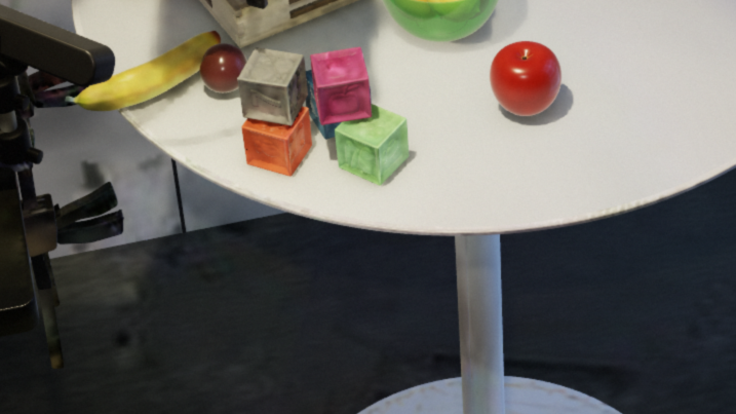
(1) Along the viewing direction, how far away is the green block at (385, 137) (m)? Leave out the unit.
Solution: 2.37
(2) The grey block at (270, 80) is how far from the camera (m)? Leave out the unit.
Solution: 2.36
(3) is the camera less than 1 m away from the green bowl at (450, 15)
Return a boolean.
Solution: False
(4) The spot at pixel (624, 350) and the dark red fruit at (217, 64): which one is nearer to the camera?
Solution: dark red fruit at (217, 64)
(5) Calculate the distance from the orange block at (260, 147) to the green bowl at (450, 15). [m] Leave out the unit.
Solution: 0.26
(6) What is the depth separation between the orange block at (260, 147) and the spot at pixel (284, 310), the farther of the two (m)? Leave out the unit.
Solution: 1.34
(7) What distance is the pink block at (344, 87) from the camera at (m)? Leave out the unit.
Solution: 2.36
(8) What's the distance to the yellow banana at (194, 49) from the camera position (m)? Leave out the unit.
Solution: 2.51
